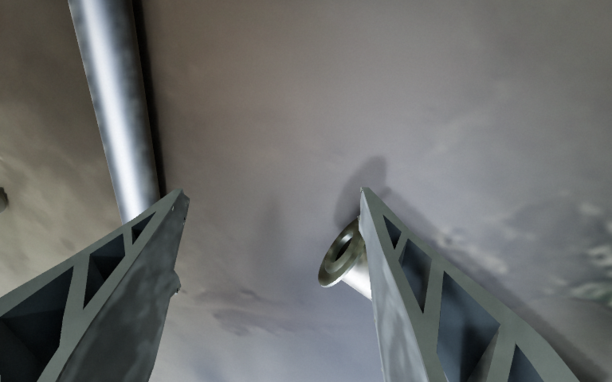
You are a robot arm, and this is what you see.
* **camera depth of the smooth silver metal tube located at x=105, y=52 (cm):** 15.2
* **camera depth of the spot at pixel x=295, y=86 (cm):** 15.5
* **camera depth of the spot at pixel x=122, y=72 (cm):** 15.9
* **camera depth of the spot at pixel x=500, y=1 (cm):** 11.6
* **camera depth of the spot at pixel x=286, y=192 (cm):** 19.0
* **camera depth of the spot at pixel x=124, y=5 (cm):** 14.7
* **nearest to cam (the spot at pixel x=364, y=253|the spot at pixel x=528, y=96):** spot at pixel x=528, y=96
